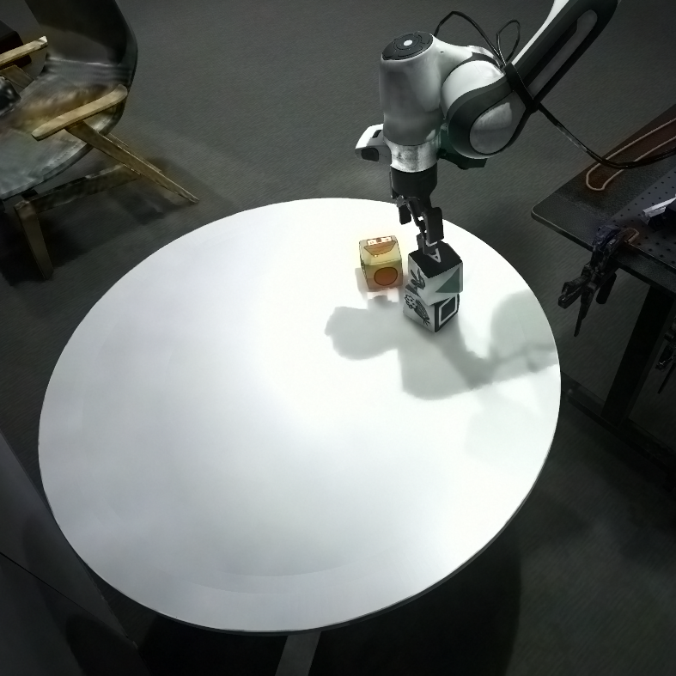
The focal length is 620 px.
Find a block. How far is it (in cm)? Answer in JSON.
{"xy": [429, 277], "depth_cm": 110.5}
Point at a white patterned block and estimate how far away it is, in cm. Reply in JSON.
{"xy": [440, 315], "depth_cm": 120.0}
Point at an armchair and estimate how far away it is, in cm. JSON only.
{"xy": [76, 3], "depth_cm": 227.5}
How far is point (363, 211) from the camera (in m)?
1.477
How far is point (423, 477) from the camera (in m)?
1.036
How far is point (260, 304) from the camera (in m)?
1.316
